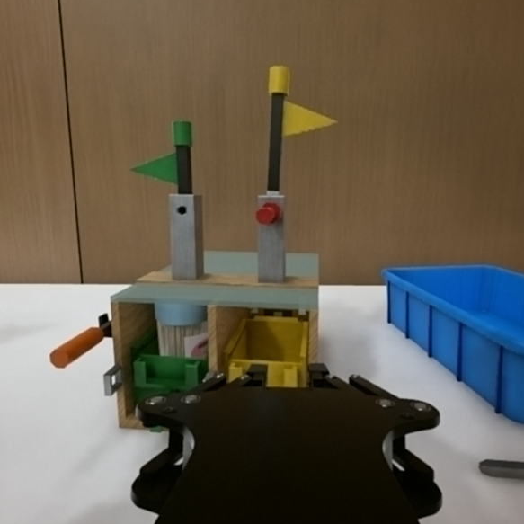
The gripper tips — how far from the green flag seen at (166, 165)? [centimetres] 18.8 centimetres
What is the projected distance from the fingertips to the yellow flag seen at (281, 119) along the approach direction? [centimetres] 6.6 centimetres
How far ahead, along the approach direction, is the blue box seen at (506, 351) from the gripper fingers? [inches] 3.6 inches
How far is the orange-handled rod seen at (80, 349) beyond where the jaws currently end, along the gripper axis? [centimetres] 4.0 centimetres
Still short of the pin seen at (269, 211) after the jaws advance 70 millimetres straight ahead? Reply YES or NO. NO
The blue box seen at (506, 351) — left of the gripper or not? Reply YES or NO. NO
